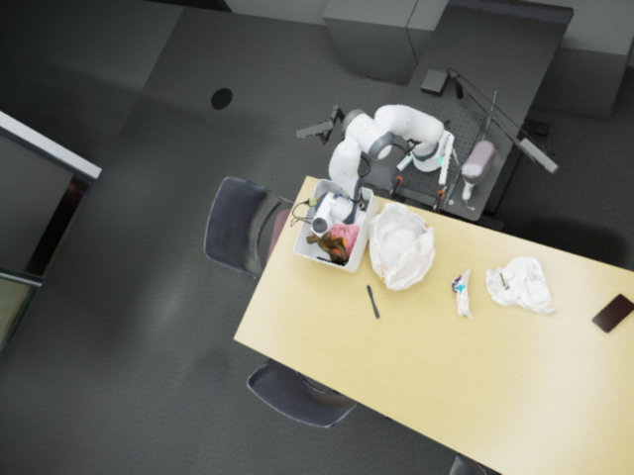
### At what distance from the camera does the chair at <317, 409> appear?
2.27 m

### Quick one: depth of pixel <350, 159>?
1.92 m

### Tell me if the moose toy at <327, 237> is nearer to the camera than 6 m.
yes

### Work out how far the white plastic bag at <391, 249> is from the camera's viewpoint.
2.39 m

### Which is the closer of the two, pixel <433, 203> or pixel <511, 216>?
pixel <433, 203>

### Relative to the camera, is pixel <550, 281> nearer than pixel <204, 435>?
yes

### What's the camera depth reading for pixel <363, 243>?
2.40 m

